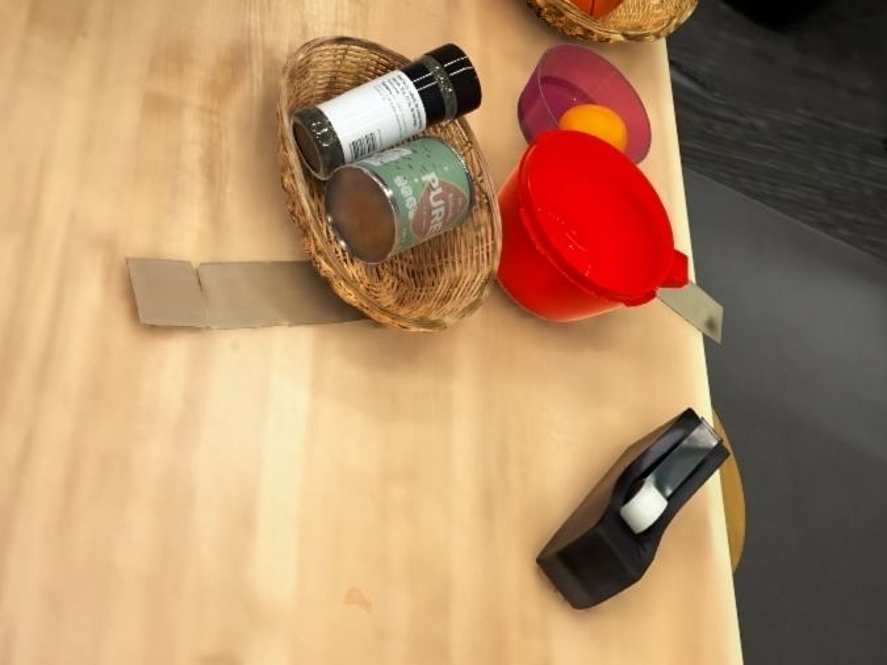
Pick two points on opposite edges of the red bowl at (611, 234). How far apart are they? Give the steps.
Real span ~ 13.1 cm
Opposite edges: (533, 143), (612, 309)
Span in the image = sqrt((612 - 533)**2 + (309 - 143)**2) = 184 px
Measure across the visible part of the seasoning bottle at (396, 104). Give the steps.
Real span ~ 11.2 cm
Opposite edges: (298, 151), (450, 80)
Span in the image = sqrt((450 - 298)**2 + (151 - 80)**2) = 168 px
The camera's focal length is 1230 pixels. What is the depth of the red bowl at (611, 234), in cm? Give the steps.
Distance = focal length * real span / span in the image = 1230 * 13.1 / 184 = 87.6 cm
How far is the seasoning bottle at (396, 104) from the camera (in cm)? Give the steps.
Distance = focal length * real span / span in the image = 1230 * 11.2 / 168 = 82.0 cm
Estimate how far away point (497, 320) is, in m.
0.89
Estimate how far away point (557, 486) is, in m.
0.85
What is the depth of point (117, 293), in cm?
71.6
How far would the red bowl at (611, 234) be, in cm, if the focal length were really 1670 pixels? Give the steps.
Distance = focal length * real span / span in the image = 1670 * 13.1 / 184 = 118.9 cm
